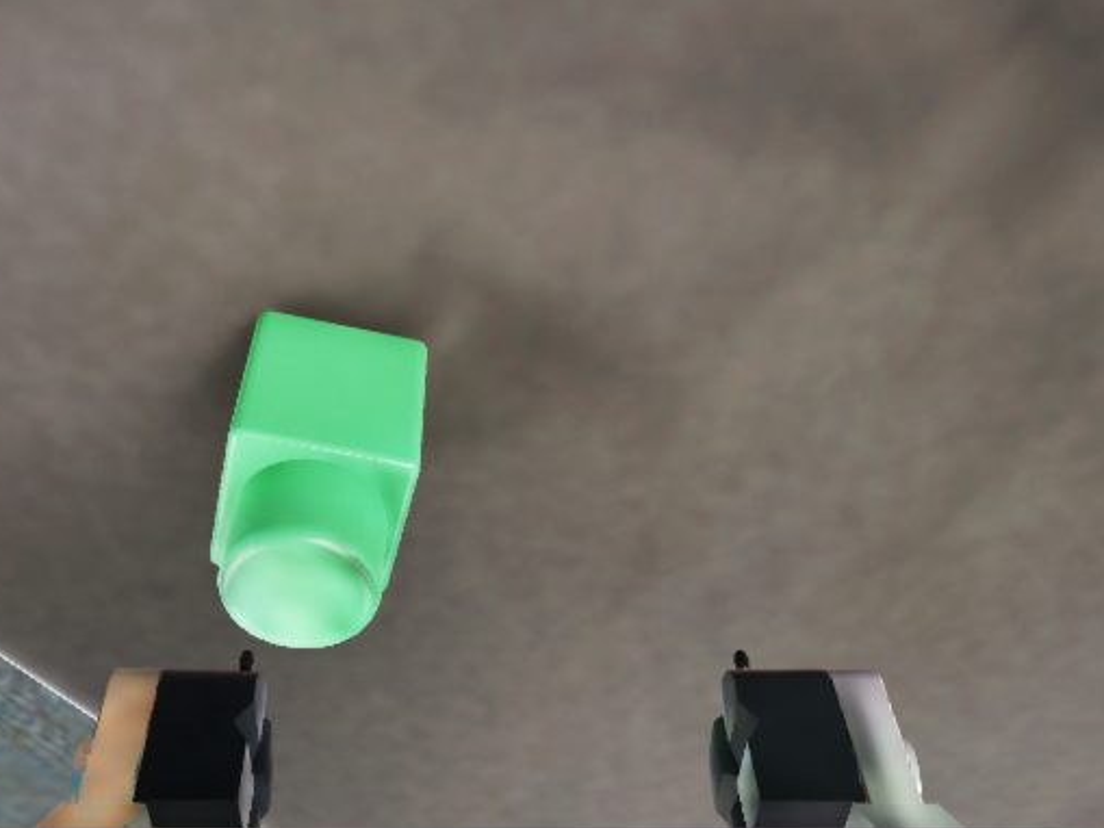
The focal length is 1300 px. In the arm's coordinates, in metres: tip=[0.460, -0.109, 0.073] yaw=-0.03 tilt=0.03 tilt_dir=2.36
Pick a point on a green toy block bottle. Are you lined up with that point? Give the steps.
Green toy block bottle: at (283, 508)
Where the gripper would land: (490, 205)
Offset right in the image ~ -0.031 m
Offset up in the image ~ -0.026 m
Image right, in the arm's axes = (cos(yaw), sin(yaw)) = (cos(-0.03), sin(-0.03)) = (1.000, -0.030)
Image up, in the arm's axes = (-sin(yaw), cos(yaw)) = (0.030, 1.000)
Move = offset right * image right + offset up * image up = -0.031 * (1.000, -0.030) + (-0.026) * (0.030, 1.000) = (-0.032, -0.025) m
New position = tip + move = (0.460, -0.109) + (-0.032, -0.025) = (0.428, -0.134) m
Distance to move = sqrt((-0.032)**2 + (-0.025)**2) = 0.041 m
Lined up (within 0.02 m)? 0.041 >= 0.02, so no
